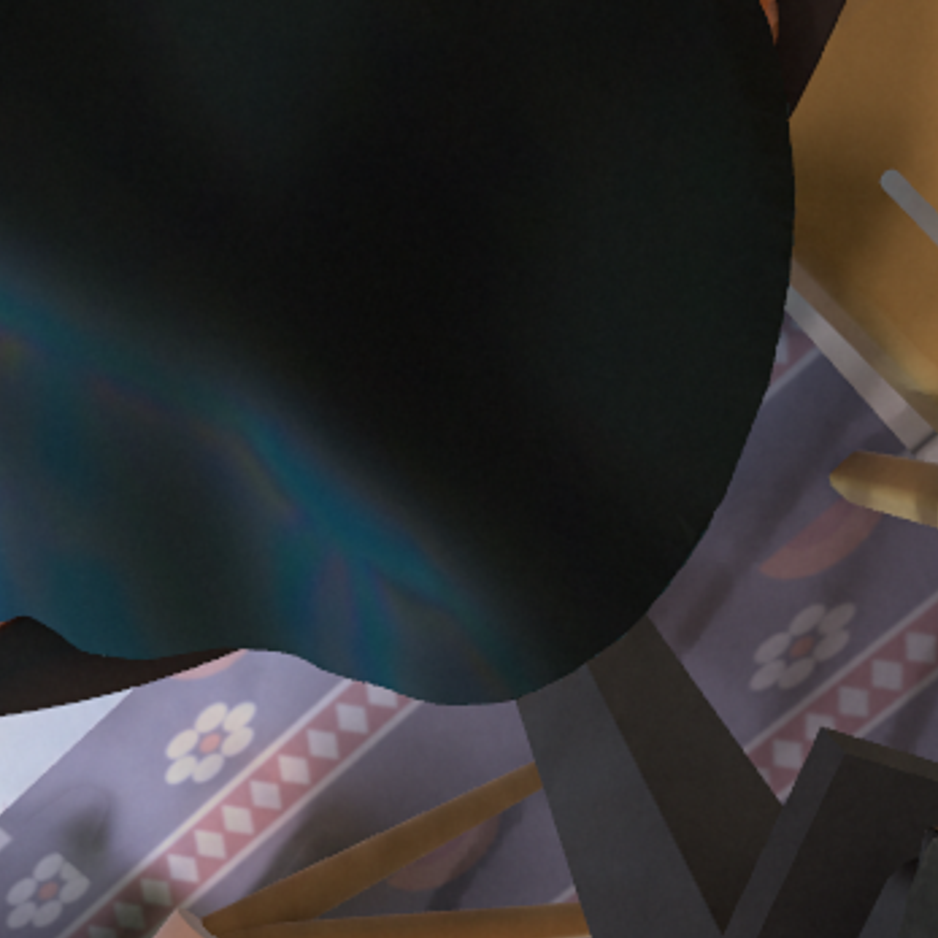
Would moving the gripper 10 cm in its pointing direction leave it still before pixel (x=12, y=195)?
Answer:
Yes.
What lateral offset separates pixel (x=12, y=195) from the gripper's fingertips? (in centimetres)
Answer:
Left: 6.4 cm.
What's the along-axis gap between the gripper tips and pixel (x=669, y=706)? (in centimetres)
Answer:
30.2 cm.
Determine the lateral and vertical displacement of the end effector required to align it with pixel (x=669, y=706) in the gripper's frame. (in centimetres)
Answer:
Right: 13.0 cm; down: 20.5 cm.
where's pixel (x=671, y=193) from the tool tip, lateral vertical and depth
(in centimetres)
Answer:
Right: 5.7 cm; up: 3.3 cm; forward: 13.8 cm.
